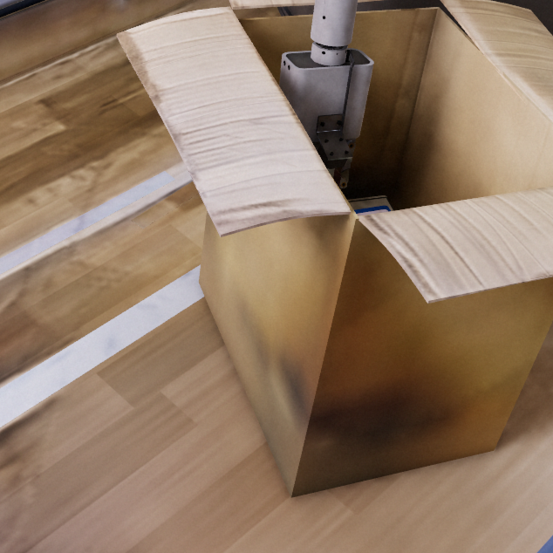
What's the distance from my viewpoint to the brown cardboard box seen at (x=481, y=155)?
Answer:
I'd estimate 117.4 cm.
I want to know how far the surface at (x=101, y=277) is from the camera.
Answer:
It's roughly 137.1 cm from the lens.
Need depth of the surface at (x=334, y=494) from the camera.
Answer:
Looks like 119.5 cm.
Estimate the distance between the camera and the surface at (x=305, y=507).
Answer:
Roughly 118.0 cm.
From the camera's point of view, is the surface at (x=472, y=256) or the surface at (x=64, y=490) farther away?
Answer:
The surface at (x=64, y=490) is more distant.
